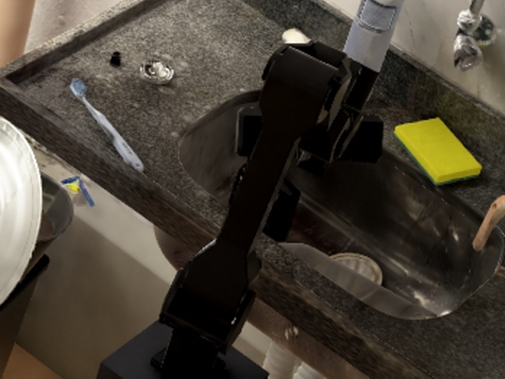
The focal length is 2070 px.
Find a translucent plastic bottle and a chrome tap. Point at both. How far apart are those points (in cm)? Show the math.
Translucent plastic bottle: pixel (368, 42), depth ≈ 277.1 cm
Chrome tap: pixel (473, 55), depth ≈ 266.9 cm
Offset across the image ≈ 13.5 cm
Depth offset = 277.1 - 266.9 = 10.2 cm
Distance = √(offset across the image² + depth offset²) = √(13.5² + 10.2²) = 16.9 cm
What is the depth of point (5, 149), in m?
3.104
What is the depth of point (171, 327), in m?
2.301
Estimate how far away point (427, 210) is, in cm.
279.3
